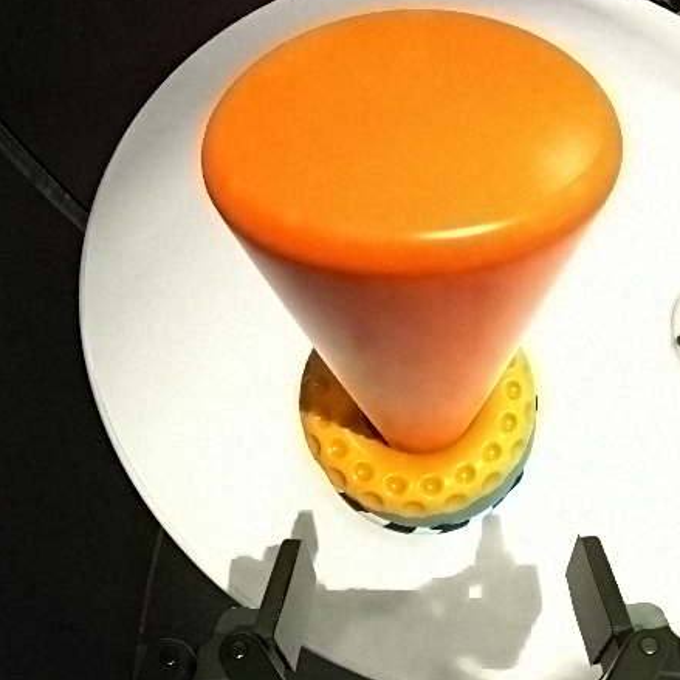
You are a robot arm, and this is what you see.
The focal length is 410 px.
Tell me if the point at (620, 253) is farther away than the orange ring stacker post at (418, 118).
Yes.
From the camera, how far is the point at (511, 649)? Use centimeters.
The camera is 15.4cm from the point at (511, 649).
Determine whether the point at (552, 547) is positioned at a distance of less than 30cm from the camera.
Yes.
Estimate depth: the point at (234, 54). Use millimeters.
Approximately 399mm.
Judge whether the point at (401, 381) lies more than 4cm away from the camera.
Yes.
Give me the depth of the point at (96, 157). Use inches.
It's 30.6in away.
